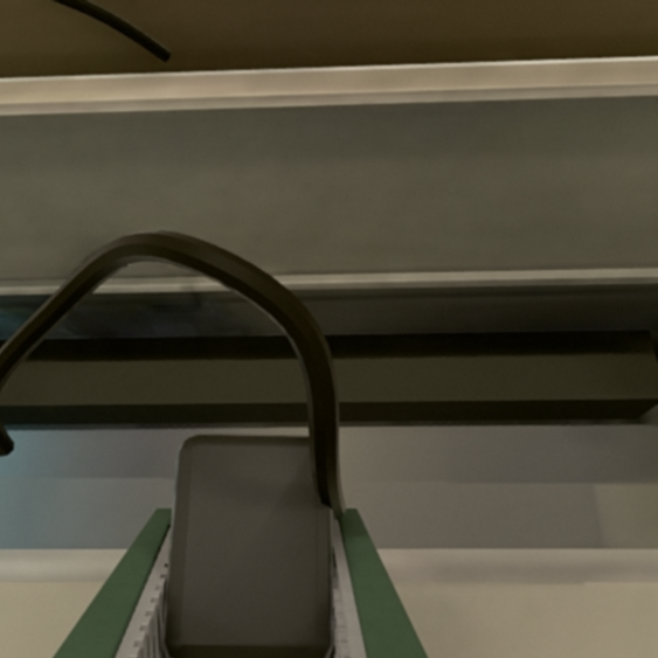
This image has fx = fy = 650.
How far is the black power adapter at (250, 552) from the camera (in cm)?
11.5
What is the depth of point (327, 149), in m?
0.241
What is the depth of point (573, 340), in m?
0.347
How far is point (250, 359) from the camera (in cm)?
35.1
